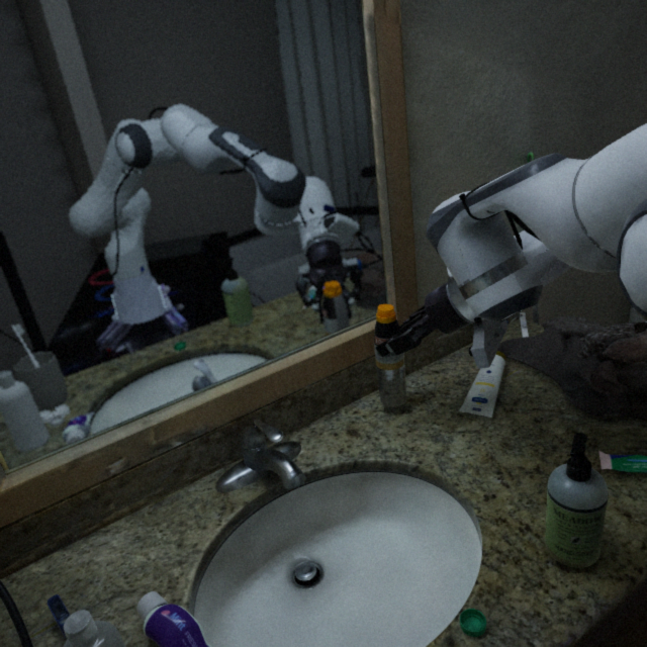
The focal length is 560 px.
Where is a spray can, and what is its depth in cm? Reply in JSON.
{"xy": [394, 385], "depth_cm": 101.8}
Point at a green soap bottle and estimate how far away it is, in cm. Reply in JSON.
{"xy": [571, 532], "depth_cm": 68.3}
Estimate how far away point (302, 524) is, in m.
0.984
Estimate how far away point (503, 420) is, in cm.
99.7
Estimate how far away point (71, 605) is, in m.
0.759
